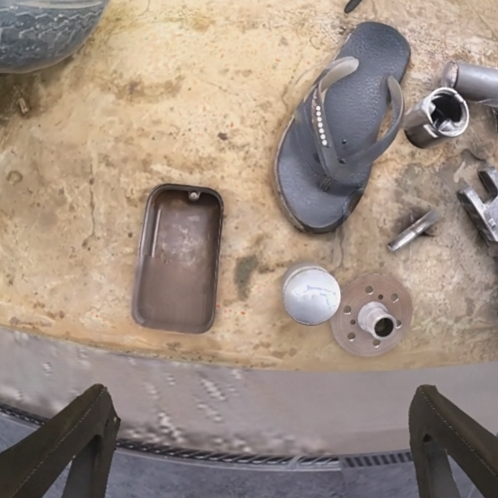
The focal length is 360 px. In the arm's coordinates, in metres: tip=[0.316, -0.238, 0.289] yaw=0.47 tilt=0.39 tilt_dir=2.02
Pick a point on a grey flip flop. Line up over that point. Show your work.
Grey flip flop: pixel (326, 178)
Going straight down, the gripper lands at: (259, 255)
Offset right in the picture ≈ 0.071 m
Offset up in the picture ≈ 0.087 m
Picture right, in the arm's axes = (cos(yaw), sin(yaw)) = (cos(0.47), sin(0.47)) = (0.892, 0.453)
Picture up, in the arm's axes = (-sin(yaw), cos(yaw)) = (-0.453, 0.892)
Move = offset right × picture right + offset up × picture up = 0.071 × (0.892, 0.453) + 0.087 × (-0.453, 0.892) = (0.024, 0.110) m
Goal = tip + move = (0.316, -0.238) + (0.024, 0.110) = (0.340, -0.128) m
Length of the move = √(0.024² + 0.110²) = 0.113 m
Lined up already (within 0.02 m)? 0.113 ≥ 0.02, so no
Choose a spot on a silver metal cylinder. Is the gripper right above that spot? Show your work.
Silver metal cylinder: pixel (310, 285)
Going straight down, the gripper lands at: (259, 255)
Offset right in the picture ≈ 0.050 m
Offset up in the picture ≈ -0.021 m
Picture right, in the arm's axes = (cos(yaw), sin(yaw)) = (cos(0.47), sin(0.47)) = (0.892, 0.453)
Picture up, in the arm's axes = (-sin(yaw), cos(yaw)) = (-0.453, 0.892)
Move = offset right × picture right + offset up × picture up = 0.050 × (0.892, 0.453) + (-0.021) × (-0.453, 0.892) = (0.054, 0.004) m
Goal = tip + move = (0.316, -0.238) + (0.054, 0.004) = (0.370, -0.234) m
Length of the move = √(0.054² + 0.004²) = 0.054 m
Lined up (within 0.02 m)? 0.054 ≥ 0.02, so no
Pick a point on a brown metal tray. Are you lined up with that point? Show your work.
Brown metal tray: pixel (166, 247)
Going straight down, the gripper lands at: (259, 255)
Offset right in the picture ≈ -0.107 m
Offset up in the picture ≈ 0.010 m
Picture right, in the arm's axes = (cos(yaw), sin(yaw)) = (cos(0.47), sin(0.47)) = (0.892, 0.453)
Picture up, in the arm's axes = (-sin(yaw), cos(yaw)) = (-0.453, 0.892)
Move = offset right × picture right + offset up × picture up = -0.107 × (0.892, 0.453) + 0.010 × (-0.453, 0.892) = (-0.100, -0.040) m
Goal = tip + move = (0.316, -0.238) + (-0.100, -0.040) = (0.216, -0.278) m
Length of the move = √((-0.100)² + (-0.040)²) = 0.108 m
Lined up (within 0.02 m)? 0.108 ≥ 0.02, so no
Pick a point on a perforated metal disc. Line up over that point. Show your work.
Perforated metal disc: pixel (362, 305)
Going straight down, the gripper lands at: (259, 255)
Offset right in the picture ≈ 0.123 m
Offset up in the picture ≈ -0.060 m
Picture right, in the arm's axes = (cos(yaw), sin(yaw)) = (cos(0.47), sin(0.47)) = (0.892, 0.453)
Picture up, in the arm's axes = (-sin(yaw), cos(yaw)) = (-0.453, 0.892)
Move = offset right × picture right + offset up × picture up = 0.123 × (0.892, 0.453) + (-0.060) × (-0.453, 0.892) = (0.137, 0.002) m
Goal = tip + move = (0.316, -0.238) + (0.137, 0.002) = (0.453, -0.236) m
Length of the move = √(0.137² + 0.002²) = 0.137 m
Lined up already (within 0.02 m)? 0.137 ≥ 0.02, so no
